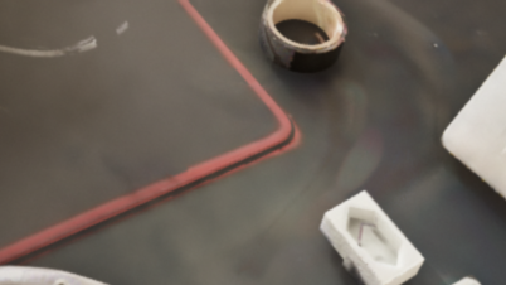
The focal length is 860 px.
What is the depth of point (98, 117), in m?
0.413
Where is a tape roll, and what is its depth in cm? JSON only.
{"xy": [283, 51], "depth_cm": 44.5}
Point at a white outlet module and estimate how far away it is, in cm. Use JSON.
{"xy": [366, 251], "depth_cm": 38.9}
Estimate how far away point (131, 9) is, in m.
0.455
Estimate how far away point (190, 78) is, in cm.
43.7
